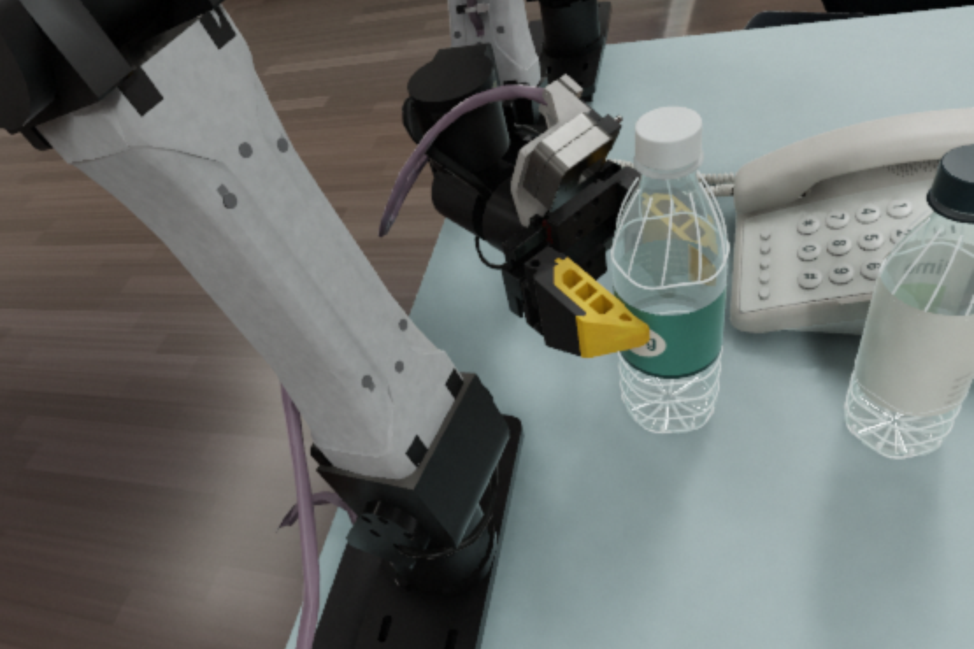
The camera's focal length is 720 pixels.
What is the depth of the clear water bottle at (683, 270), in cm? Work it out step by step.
True span ~ 5.8 cm
Endpoints: (612, 270), (726, 270)
Span in the image = 726 - 612 = 114 px
Distance = focal length * true span / span in the image = 720 * 5.8 / 114 = 36.6 cm
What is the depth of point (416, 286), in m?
1.76
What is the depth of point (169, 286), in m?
2.02
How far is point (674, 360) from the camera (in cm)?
41.5
